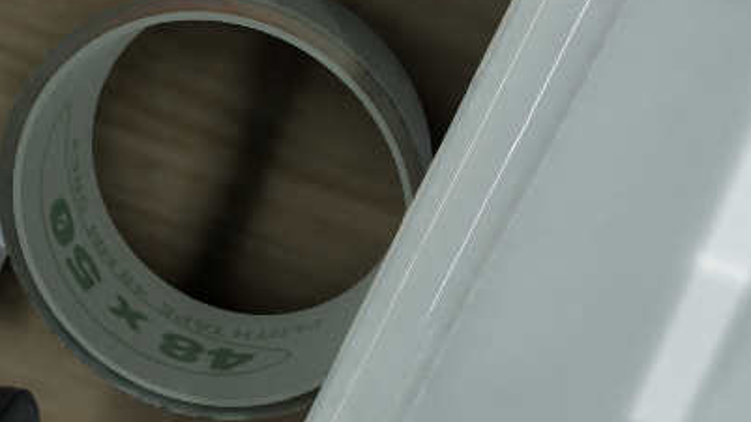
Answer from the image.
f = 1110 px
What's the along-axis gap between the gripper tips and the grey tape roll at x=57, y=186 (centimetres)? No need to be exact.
In the pointing direction, the distance still to close between the jaws and the grey tape roll at x=57, y=186 is 12cm.
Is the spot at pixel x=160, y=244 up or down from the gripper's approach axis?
To aim directly at the spot at pixel x=160, y=244, the end effector must shift, in its own frame, down.
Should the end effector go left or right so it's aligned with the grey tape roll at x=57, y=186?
Relative to the end effector, the grey tape roll at x=57, y=186 falls on the left.
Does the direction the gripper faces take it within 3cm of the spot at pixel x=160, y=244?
no
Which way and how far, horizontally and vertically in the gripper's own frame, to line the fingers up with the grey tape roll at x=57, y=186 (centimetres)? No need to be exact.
The in-plane displacement from the gripper axis to the grey tape roll at x=57, y=186 amounts to 8cm to the left and 1cm down.
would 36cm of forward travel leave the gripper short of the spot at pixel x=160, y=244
no
